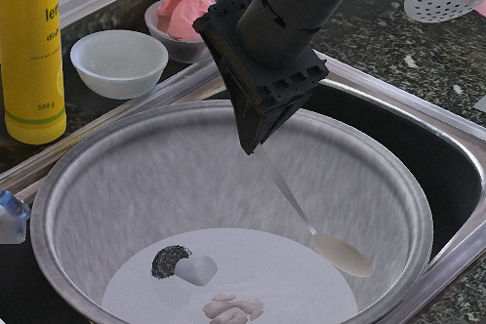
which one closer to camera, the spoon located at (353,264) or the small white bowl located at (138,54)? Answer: The spoon.
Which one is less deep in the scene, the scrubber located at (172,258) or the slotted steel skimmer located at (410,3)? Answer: The scrubber.
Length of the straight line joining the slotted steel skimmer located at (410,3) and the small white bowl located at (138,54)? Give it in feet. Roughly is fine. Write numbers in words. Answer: One foot.
